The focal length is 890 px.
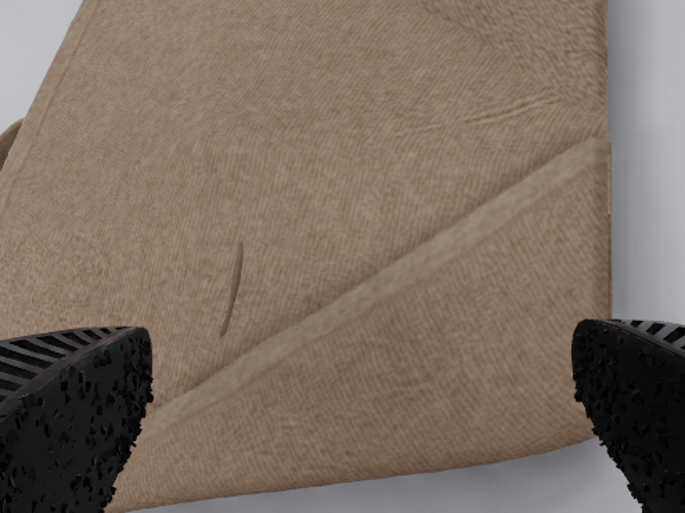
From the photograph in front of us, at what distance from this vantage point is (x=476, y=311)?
28.6 cm

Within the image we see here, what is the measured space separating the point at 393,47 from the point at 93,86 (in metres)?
0.136

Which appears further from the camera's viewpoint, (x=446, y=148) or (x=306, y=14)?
(x=306, y=14)

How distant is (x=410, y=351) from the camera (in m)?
0.287

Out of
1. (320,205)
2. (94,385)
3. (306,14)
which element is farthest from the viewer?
(306,14)

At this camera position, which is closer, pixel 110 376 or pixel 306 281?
pixel 110 376

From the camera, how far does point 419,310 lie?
291mm

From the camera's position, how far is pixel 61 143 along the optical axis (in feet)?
1.252

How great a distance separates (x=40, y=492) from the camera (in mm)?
84

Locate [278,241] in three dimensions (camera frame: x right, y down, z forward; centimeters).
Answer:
(-2.3, -0.5, 31.9)

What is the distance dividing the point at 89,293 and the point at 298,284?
9.2 cm

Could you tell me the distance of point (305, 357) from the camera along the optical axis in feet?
0.973

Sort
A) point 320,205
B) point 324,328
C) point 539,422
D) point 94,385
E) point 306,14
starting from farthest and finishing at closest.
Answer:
point 306,14, point 320,205, point 324,328, point 539,422, point 94,385

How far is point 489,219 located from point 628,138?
65 mm

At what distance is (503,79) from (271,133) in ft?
0.281

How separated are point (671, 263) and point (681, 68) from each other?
7.2 cm

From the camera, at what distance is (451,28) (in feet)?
1.083

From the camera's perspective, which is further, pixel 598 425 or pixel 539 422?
pixel 539 422

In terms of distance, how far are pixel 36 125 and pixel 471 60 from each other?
7.73 inches

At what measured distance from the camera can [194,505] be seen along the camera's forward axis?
13.96 inches

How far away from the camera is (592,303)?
10.99 inches

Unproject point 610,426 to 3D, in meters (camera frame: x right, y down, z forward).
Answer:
(0.034, 0.022, 0.113)

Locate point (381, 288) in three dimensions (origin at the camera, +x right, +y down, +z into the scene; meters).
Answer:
(0.013, 0.011, 0.296)
